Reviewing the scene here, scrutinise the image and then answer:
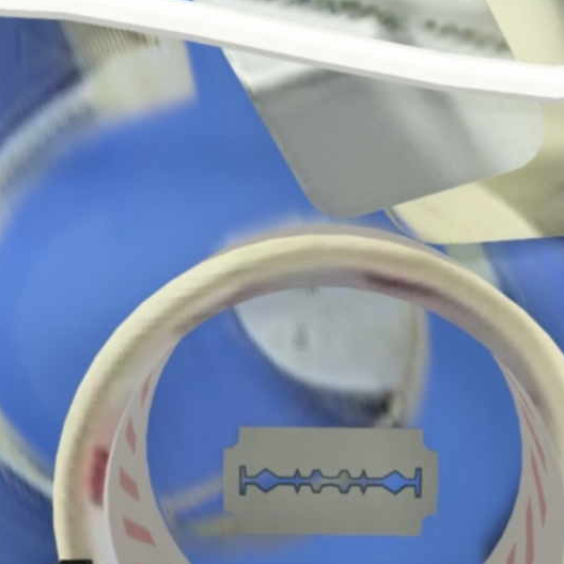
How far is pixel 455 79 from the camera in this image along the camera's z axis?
0.306 ft

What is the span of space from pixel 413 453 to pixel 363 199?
8.4 cm

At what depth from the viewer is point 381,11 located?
99 mm

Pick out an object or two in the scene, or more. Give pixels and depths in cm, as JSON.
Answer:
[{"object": "silver razor blade", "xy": [291, 442], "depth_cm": 17.3}, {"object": "cream tape roll", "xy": [541, 530], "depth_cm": 15.2}]

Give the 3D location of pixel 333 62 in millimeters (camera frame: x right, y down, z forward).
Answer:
(5, -23, 93)

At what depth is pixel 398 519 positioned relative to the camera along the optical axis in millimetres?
174

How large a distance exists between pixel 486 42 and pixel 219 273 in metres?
0.057

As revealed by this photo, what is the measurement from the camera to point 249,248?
138mm

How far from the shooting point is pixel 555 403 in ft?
0.448

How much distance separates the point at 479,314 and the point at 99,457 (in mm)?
63

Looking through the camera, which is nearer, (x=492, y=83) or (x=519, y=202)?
(x=492, y=83)

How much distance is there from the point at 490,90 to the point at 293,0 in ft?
0.080

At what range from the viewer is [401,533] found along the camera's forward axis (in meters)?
0.174

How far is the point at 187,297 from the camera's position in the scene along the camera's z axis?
139mm

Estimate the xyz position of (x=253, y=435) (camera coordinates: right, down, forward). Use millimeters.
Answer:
(-5, 29, 174)

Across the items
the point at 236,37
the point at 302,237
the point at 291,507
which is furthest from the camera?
the point at 291,507

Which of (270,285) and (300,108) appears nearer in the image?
(300,108)

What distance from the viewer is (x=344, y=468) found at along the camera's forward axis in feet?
0.568
